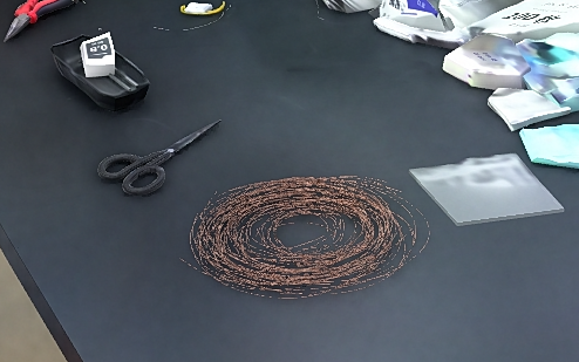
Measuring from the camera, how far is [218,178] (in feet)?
7.089

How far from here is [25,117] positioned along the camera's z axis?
7.341ft

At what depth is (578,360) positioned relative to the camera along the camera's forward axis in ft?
6.412

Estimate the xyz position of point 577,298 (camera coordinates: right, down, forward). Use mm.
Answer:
(249, 102, 2024)

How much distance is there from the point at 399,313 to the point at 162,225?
0.241m

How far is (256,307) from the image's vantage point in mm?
2004

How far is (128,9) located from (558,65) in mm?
448

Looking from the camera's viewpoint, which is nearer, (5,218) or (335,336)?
(335,336)

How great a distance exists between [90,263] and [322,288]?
0.206 m

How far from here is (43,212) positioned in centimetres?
211.1

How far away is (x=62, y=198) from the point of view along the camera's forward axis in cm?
213.0

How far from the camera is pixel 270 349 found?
6.422ft

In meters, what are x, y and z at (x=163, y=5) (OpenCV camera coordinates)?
(-0.130, -0.182, 2.414)

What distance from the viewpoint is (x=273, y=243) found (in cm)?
208.0

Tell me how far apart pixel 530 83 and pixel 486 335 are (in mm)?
383

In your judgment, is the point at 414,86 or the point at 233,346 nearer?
the point at 233,346

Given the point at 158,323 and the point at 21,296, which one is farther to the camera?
the point at 21,296
